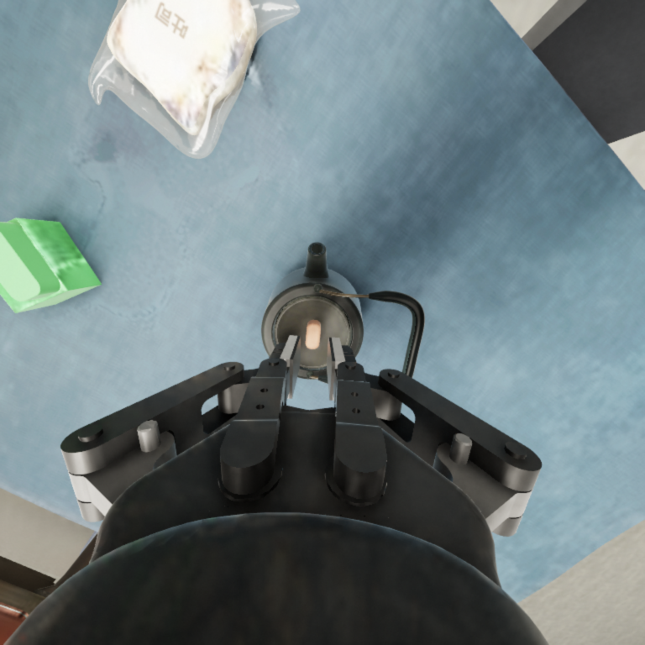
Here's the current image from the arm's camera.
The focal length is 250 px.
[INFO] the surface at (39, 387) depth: 280 mm
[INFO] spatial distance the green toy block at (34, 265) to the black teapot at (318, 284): 224 mm
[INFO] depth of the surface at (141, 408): 80 mm
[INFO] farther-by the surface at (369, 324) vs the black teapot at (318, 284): 82 mm
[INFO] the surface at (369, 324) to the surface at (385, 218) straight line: 102 mm
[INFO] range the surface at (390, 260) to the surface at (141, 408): 221 mm
